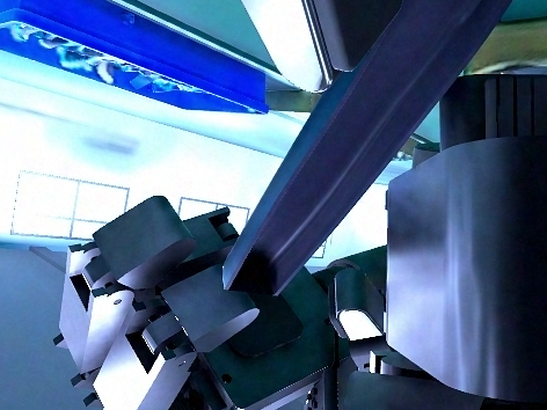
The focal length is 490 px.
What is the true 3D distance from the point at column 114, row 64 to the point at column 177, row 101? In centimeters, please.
About 17.0 cm.
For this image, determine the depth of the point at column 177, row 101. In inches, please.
About 44.4 in.
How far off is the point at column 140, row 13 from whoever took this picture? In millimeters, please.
About 743 mm.
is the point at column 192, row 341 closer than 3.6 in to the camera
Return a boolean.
False
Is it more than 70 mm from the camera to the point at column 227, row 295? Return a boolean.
True
